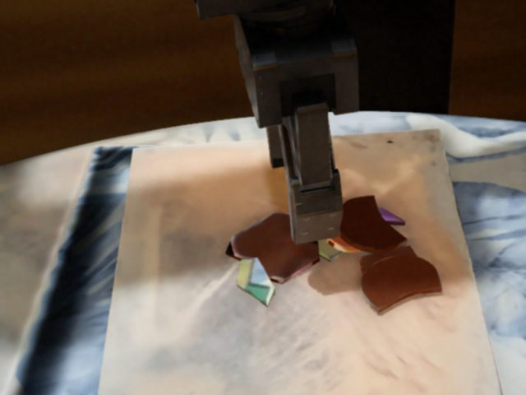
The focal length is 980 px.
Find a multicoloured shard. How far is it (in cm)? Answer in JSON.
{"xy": [257, 282], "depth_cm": 60.1}
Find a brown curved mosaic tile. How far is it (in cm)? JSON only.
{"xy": [354, 227], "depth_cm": 62.2}
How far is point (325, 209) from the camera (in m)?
0.534
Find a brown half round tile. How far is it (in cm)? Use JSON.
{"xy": [394, 277], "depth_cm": 59.2}
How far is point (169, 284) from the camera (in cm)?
61.4
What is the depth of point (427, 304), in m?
0.585
